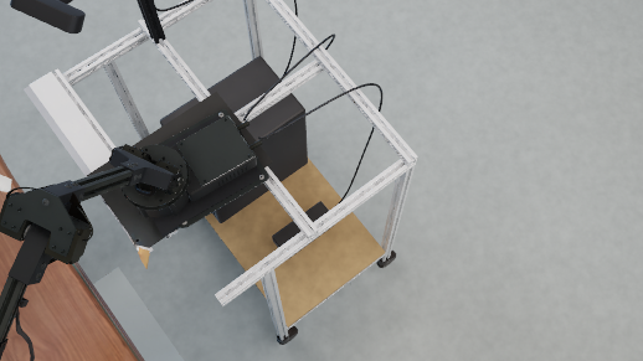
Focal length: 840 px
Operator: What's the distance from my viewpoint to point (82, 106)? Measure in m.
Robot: 1.43 m
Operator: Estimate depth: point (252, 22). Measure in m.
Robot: 1.71 m
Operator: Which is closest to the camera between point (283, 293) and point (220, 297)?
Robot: Point (220, 297)
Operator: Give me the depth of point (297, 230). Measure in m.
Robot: 1.89 m
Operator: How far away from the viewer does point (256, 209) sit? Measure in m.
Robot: 1.95 m
